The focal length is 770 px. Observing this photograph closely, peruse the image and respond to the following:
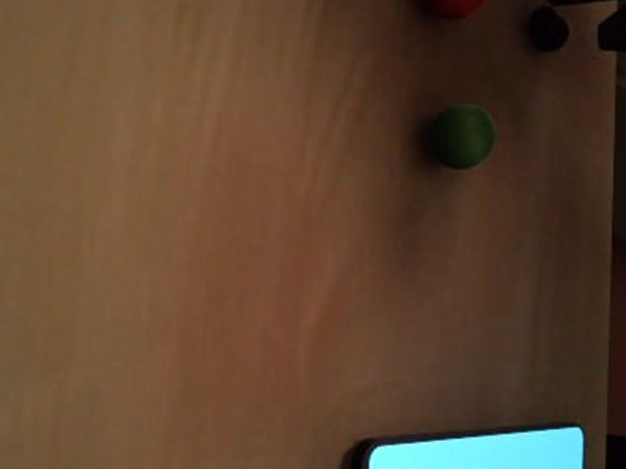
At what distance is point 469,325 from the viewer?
0.348 m

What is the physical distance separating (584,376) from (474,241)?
0.116 metres

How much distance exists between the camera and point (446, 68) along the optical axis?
0.346m

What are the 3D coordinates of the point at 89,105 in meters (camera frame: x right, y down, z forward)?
(-0.067, -0.039, 0.237)

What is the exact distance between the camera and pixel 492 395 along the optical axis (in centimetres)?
35.6

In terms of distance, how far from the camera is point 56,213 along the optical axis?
22.8 cm

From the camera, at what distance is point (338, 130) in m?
0.302

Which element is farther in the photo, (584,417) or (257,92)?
(584,417)

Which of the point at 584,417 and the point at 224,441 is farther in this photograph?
the point at 584,417

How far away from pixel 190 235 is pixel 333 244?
0.063 metres

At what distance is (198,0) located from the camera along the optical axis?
264 mm

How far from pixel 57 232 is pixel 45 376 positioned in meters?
0.042

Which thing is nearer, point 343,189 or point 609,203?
point 343,189

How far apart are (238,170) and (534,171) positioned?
0.182 metres

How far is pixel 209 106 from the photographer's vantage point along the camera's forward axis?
26.4 cm

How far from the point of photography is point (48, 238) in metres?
0.226

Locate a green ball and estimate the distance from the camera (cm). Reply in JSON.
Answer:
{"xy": [454, 125], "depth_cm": 31.5}

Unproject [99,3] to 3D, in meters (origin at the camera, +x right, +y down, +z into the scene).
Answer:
(-0.065, -0.070, 0.241)
